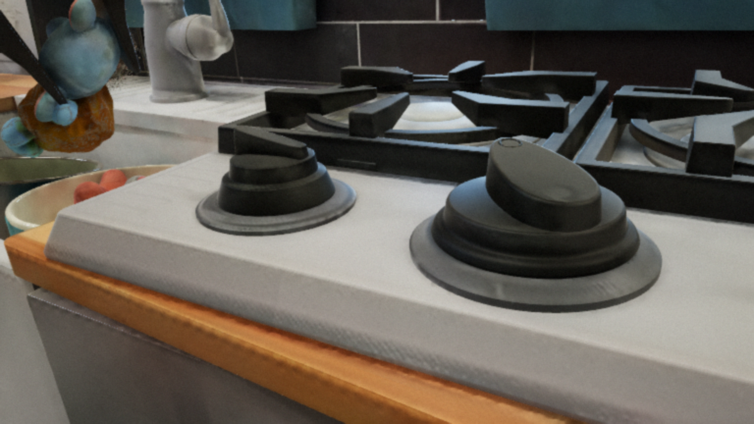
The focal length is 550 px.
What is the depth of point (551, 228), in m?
0.12
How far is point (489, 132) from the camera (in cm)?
19.9
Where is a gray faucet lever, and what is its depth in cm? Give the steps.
Location: (216, 32)
Edge pixels: (190, 15), (216, 58)
Size in pixels = sqrt((216 - 190)**2 + (58 - 15)**2) = 50 px
True size ~ 3.4 cm
Distance from the camera = focal length * true size / size in pixels = 550 * 3.4 / 50 = 37.4 cm
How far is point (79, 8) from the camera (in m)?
0.25
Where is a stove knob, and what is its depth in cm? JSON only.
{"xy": [540, 195], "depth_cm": 11.7}
